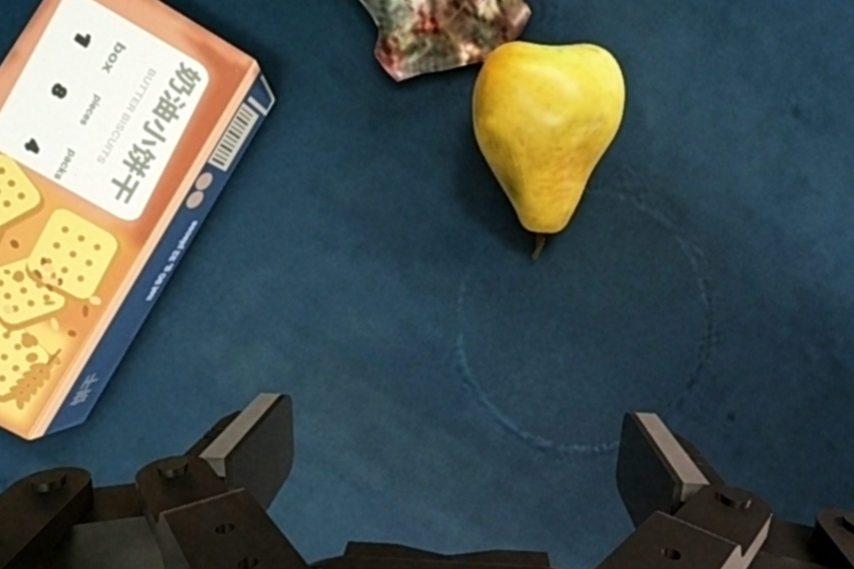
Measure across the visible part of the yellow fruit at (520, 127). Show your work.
True size ≈ 6.9 cm
Opposite edges: (472, 102), (593, 167)
Size in the image = √((593 - 472)² + (167 - 102)²) = 137 px
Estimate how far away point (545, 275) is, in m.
0.33
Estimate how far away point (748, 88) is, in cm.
34.3
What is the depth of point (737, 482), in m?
0.35
